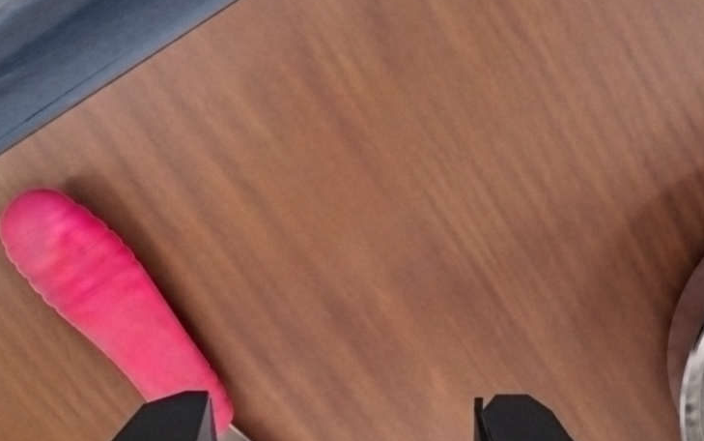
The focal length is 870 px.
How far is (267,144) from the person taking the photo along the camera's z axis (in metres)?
0.207

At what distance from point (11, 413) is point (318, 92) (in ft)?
0.381

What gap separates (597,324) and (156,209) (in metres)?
0.114

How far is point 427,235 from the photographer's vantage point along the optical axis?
0.701 ft

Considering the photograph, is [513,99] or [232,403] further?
[232,403]

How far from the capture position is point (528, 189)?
0.689ft

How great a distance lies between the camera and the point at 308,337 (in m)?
0.222

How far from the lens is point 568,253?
0.215m

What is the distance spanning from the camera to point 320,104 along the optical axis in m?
0.204

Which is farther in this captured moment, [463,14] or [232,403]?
[232,403]

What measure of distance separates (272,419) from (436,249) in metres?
0.063

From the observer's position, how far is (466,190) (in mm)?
210

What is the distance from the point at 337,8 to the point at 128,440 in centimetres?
10.6

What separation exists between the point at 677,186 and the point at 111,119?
13.6 centimetres

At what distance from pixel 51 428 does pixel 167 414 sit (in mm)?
100

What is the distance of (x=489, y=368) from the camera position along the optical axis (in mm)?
225

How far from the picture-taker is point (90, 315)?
20.5 centimetres

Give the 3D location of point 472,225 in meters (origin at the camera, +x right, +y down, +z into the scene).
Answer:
(0.030, 0.001, 0.213)

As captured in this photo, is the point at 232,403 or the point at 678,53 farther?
the point at 232,403

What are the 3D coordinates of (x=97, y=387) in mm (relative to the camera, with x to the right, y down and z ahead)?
(-66, 43, 226)

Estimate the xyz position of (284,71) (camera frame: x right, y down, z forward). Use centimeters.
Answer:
(-1.6, -3.4, 20.1)
